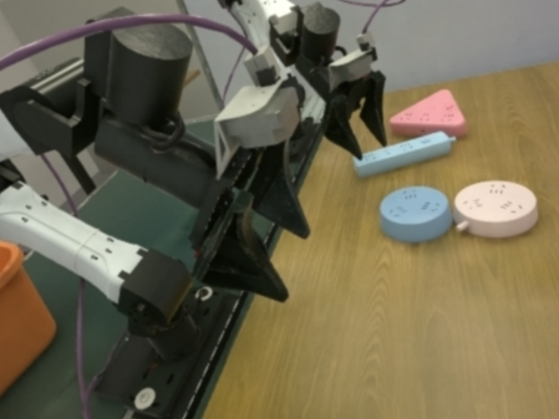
does the camera sit more than 70 centimeters from the pink triangular power strip at (443,110) Yes
What depth does the camera see the pink round socket at (486,214) at? (in centimetres) Just the number. 58.2
How far is the blue round socket at (410,207) from where the picture was taken? (in centimetres) Just the number. 63.1
Work out how far point (432,156) is from the camera's viewpoint. (in centimetres) Just the number. 77.7
Say the depth of the light blue long power strip at (382,156). (in centimetres) Just the number. 78.3
Assess if point (137,78) is at a larger distance from the camera than point (493,388). No
For point (141,361) and point (115,276), which is farther from the camera? point (141,361)
From the camera, how far is point (533,279)? (in centimetres) Just the number. 51.4
